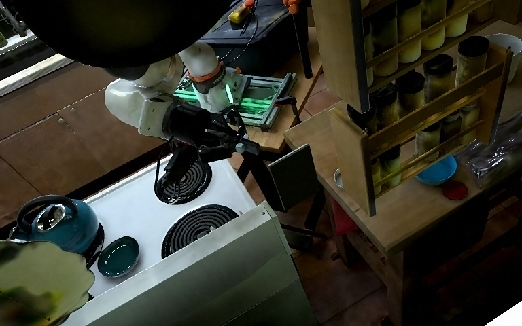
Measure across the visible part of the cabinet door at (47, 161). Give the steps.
Real span ≈ 41.0 cm
Endpoints: (26, 179), (77, 137)
Span in pixels = sqrt((77 - 26)^2 + (179 - 137)^2) = 66 px
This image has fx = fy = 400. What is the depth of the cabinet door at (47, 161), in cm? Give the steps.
Distance from the camera = focal length * real span / span in pixels = 400 * 41.0 / 66 = 248.5 cm
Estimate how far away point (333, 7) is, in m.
0.513
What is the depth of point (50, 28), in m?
0.429
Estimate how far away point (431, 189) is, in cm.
103.6
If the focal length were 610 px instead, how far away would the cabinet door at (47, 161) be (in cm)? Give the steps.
Distance from the camera = focal length * real span / span in pixels = 610 * 41.0 / 66 = 378.9 cm
